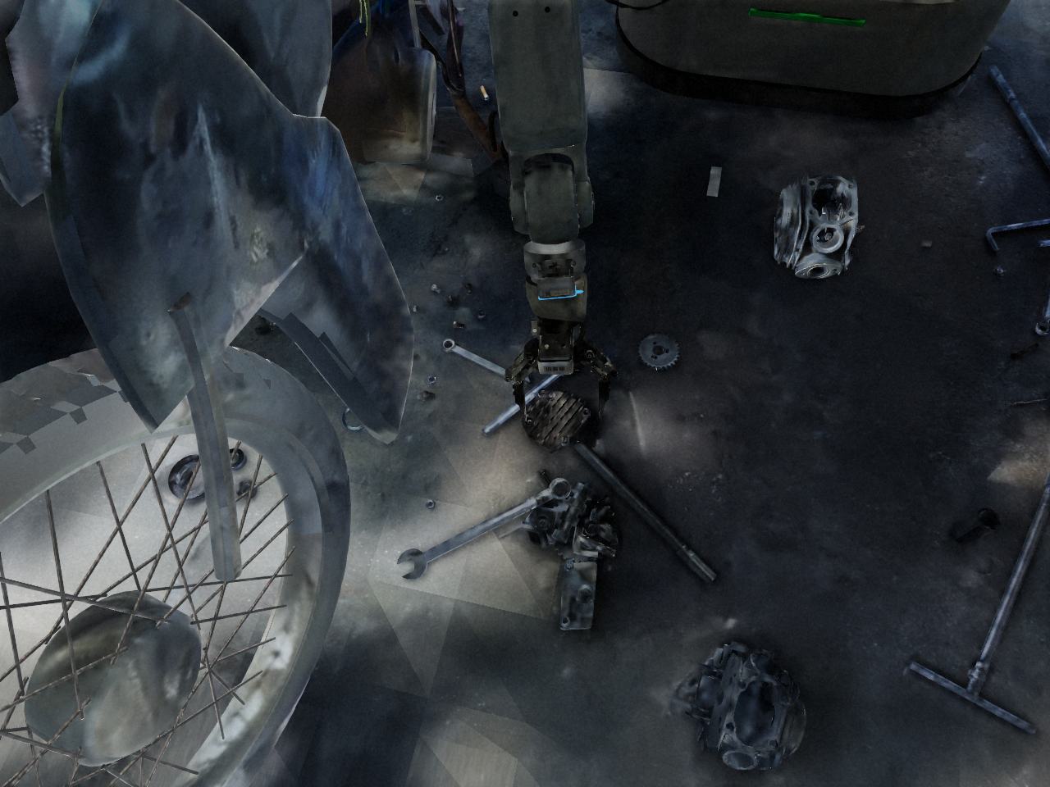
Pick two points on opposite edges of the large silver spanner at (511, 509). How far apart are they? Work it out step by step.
Physical size ≈ 22.4 cm
Opposite edges: (414, 563), (566, 480)
Apparent size = sqrt((566 - 414)^2 + (563 - 480)^2) = 173 px
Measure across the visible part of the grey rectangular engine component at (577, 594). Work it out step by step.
Physical size ≈ 8.2 cm
Opposite edges: (575, 629), (580, 562)
Apparent size = sqrt((580 - 575)^2 + (629 - 562)^2) = 67 px
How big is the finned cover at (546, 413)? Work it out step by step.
Physical size ≈ 7.7 cm
Opposite edges: (531, 404), (576, 432)
Apparent size = sqrt((576 - 531)^2 + (432 - 404)^2) = 53 px
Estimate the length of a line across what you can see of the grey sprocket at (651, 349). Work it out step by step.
Physical size ≈ 6.3 cm
Opposite edges: (636, 347), (679, 355)
Apparent size = sqrt((679 - 636)^2 + (355 - 347)^2) = 44 px
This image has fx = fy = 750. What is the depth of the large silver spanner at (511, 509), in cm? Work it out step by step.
Distance from the camera = focal length * physical size / apparent size = 750 * 22.4 / 173 = 97.1 cm
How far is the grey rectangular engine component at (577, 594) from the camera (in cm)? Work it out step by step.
Distance from the camera = focal length * physical size / apparent size = 750 * 8.2 / 67 = 91.8 cm
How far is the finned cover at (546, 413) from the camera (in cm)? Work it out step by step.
Distance from the camera = focal length * physical size / apparent size = 750 * 7.7 / 53 = 109.0 cm
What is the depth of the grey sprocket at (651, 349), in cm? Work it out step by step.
Distance from the camera = focal length * physical size / apparent size = 750 * 6.3 / 44 = 107.4 cm
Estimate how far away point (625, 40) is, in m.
1.240
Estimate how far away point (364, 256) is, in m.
0.617
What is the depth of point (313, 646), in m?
0.816
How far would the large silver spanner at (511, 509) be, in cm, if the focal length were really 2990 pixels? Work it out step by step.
Distance from the camera = focal length * physical size / apparent size = 2990 * 22.4 / 173 = 387.1 cm
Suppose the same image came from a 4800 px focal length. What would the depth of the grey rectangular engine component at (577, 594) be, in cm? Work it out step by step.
Distance from the camera = focal length * physical size / apparent size = 4800 * 8.2 / 67 = 587.5 cm
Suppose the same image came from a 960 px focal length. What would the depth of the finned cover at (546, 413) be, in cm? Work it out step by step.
Distance from the camera = focal length * physical size / apparent size = 960 * 7.7 / 53 = 139.5 cm
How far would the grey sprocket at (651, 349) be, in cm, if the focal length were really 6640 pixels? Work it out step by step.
Distance from the camera = focal length * physical size / apparent size = 6640 * 6.3 / 44 = 950.7 cm
